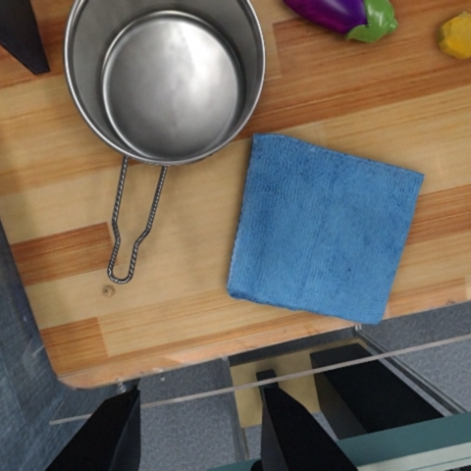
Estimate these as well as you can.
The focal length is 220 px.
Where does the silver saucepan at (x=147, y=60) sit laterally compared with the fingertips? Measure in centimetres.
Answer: 3.3 centimetres to the left
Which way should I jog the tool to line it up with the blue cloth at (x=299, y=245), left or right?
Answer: right
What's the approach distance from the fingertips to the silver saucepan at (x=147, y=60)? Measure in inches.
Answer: about 3.2 inches
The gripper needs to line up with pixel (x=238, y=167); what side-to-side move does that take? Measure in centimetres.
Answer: 2.3 centimetres to the right
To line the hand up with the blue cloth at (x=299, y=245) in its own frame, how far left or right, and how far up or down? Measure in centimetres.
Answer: 6.1 centimetres to the right, then 4.4 centimetres up
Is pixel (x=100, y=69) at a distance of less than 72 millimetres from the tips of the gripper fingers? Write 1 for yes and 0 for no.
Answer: 0
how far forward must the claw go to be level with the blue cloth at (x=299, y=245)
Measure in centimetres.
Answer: about 7.7 centimetres
